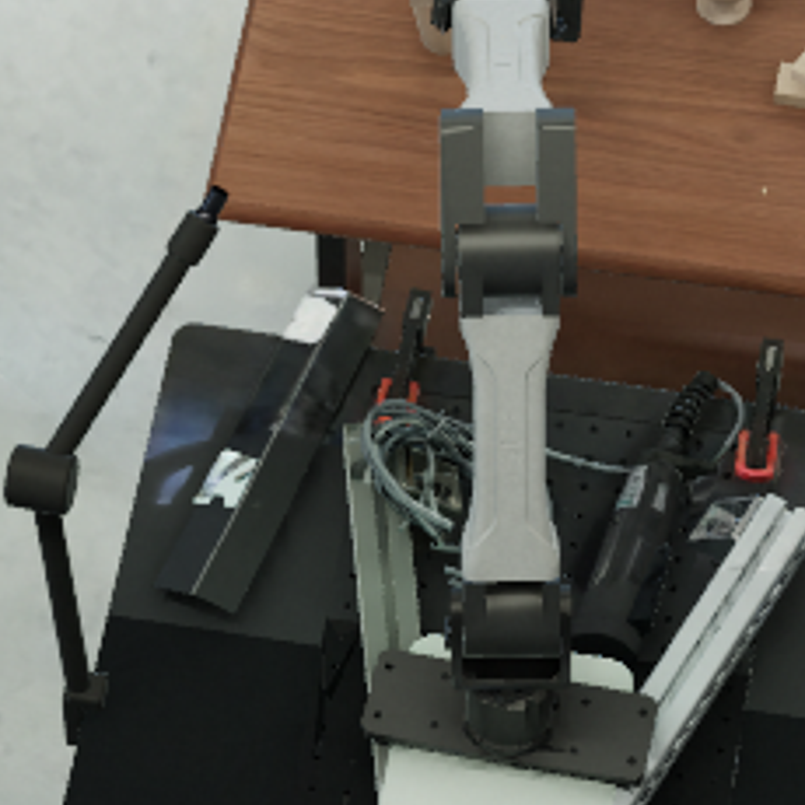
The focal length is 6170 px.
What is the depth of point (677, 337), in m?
5.36
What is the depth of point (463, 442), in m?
4.44
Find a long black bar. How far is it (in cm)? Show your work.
Pixel: (232, 537)
Endpoints: (234, 430), (307, 467)
Apparent span = √((307 - 234)² + (467 - 430)²) = 82 px
Actual span ≈ 6.2 cm
Distance from the camera = focal length × actual span / apparent span = 6170 × 6.2 / 82 = 466.5 cm
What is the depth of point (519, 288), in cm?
409.5
